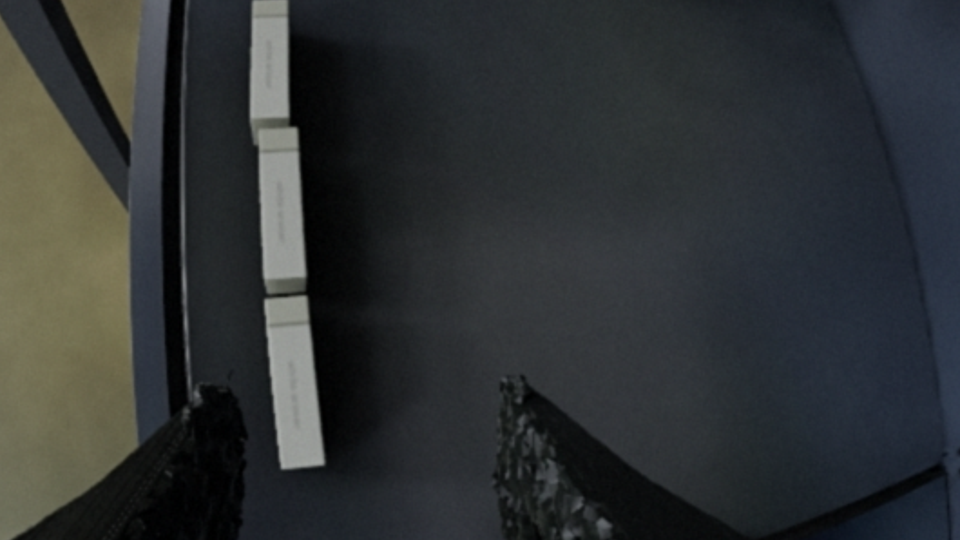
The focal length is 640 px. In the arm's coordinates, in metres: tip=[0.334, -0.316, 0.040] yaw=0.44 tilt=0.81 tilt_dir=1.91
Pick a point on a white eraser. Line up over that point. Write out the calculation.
White eraser: at (274, 178)
Where the gripper would land: (340, 423)
Error right in the image ≈ -0.017 m
Error up in the image ≈ 0.062 m
Image right, in the arm's axes = (cos(yaw), sin(yaw)) = (cos(0.44), sin(0.44)) = (0.905, 0.426)
Image up, in the arm's axes = (-sin(yaw), cos(yaw)) = (-0.426, 0.905)
Move = error right * image right + error up * image up = -0.017 * (0.905, 0.426) + 0.062 * (-0.426, 0.905) = (-0.042, 0.049) m
Target = tip + move = (0.334, -0.316) + (-0.042, 0.049) = (0.292, -0.267) m
Distance to move = sqrt((-0.042)^2 + 0.049^2) = 0.065 m
Lined up before the move (within 0.02 m)? 0.065 >= 0.02, so no
